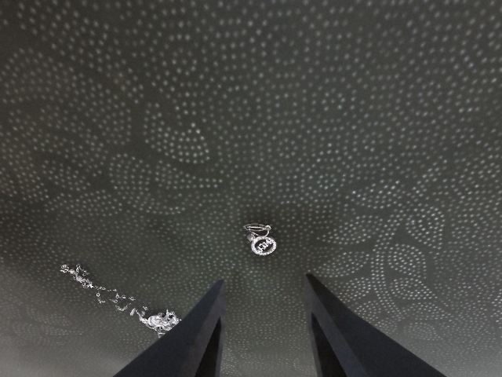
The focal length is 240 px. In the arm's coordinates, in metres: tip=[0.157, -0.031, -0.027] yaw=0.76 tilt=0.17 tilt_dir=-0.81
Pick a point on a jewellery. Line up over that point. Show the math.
Jewellery: at (252, 237)
Where the gripper would land: (262, 248)
Offset right in the image ~ -0.005 m
Offset up in the image ~ 0.012 m
Image right, in the arm's axes = (cos(yaw), sin(yaw)) = (cos(0.76), sin(0.76)) = (0.725, 0.689)
Image up, in the arm's axes = (-sin(yaw), cos(yaw)) = (-0.689, 0.725)
Move = offset right * image right + offset up * image up = -0.005 * (0.725, 0.689) + 0.012 * (-0.689, 0.725) = (-0.012, 0.005) m
Goal = tip + move = (0.157, -0.031) + (-0.012, 0.005) = (0.145, -0.026) m
Length of the move = sqrt((-0.012)**2 + 0.005**2) = 0.013 m
Lined up already (within 0.02 m)? 0.013 < 0.02, so yes
